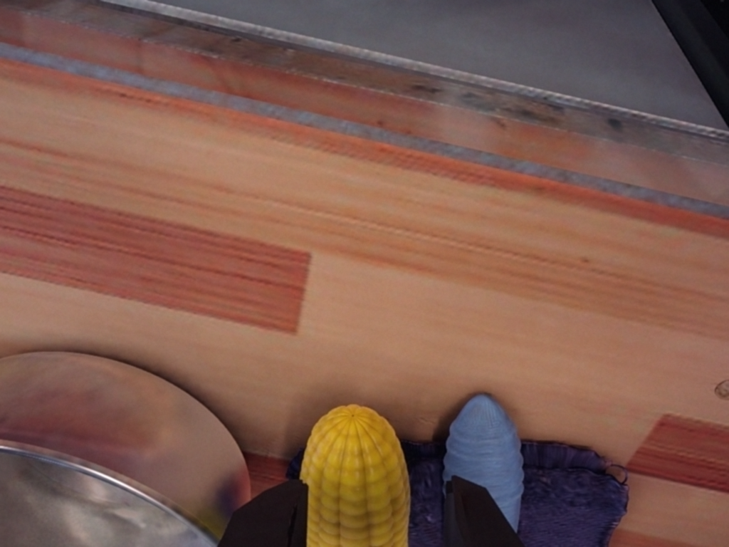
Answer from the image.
**Question:** Which is closer: pixel (519, 489), pixel (85, 120)?
**Answer:** pixel (85, 120)

**Question:** What distance separates pixel (213, 481) from the camera (centimeters)?
**Answer:** approx. 20cm

**Question:** Quick one: depth of pixel (6, 137) (centimeters)?
**Answer:** approx. 17cm

**Question:** i need the depth for pixel (513, 330)
I need it in centimeters.
**Answer:** approx. 19cm

**Question:** Please verify whether the lens is less than 10cm from pixel (178, 481).
**Answer:** no

**Question:** what is distance of pixel (517, 451) to the camera
I need it in centimeters.
**Answer:** approx. 20cm

